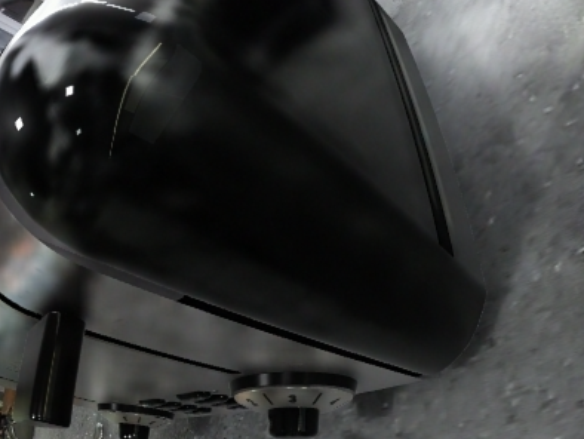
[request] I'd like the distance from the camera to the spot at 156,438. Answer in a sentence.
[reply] The spot at 156,438 is at a depth of 28.8 centimetres.
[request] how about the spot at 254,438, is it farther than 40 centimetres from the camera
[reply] No
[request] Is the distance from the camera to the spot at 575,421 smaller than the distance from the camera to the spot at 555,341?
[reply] Yes
